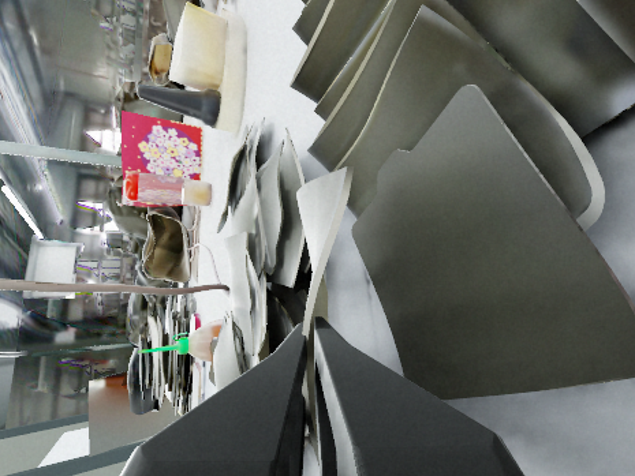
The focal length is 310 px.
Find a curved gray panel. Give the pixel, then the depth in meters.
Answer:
(481, 239), 0.144 meters

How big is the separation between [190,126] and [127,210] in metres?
0.701

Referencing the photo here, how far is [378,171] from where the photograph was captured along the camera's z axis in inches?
7.92

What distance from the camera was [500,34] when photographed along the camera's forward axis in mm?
138

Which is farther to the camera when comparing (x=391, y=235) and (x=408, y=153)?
(x=391, y=235)

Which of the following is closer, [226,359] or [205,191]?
[226,359]

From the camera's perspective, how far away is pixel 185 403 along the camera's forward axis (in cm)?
85.6

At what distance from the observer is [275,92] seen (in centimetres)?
42.5

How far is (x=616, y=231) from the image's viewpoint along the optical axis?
12.2 cm

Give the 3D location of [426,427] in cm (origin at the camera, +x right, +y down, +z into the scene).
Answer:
(1.4, 2.4, 4.1)

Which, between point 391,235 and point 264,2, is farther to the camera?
point 264,2

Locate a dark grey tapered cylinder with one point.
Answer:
(180, 101)

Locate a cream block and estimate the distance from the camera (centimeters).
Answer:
(217,48), 53.7 centimeters

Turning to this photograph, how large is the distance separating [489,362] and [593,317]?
5.1 cm

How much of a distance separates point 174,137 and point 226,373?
28.78 inches

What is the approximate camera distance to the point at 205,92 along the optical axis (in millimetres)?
542

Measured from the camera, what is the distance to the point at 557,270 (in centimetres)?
11.7

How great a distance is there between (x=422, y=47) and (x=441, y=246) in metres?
0.101

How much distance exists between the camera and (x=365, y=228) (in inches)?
8.83

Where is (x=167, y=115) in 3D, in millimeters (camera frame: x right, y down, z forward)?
(-649, -531, 1312)
